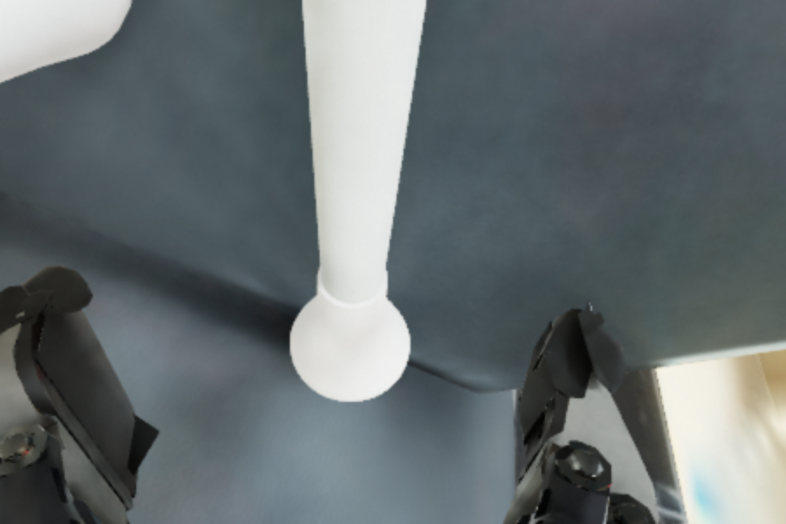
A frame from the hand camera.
Compared with the fingertips, the white leg segment at (365, 341) sits off to the side by 17 millimetres right.
From the lens, the white leg segment at (365, 341) is about 210 millimetres away.
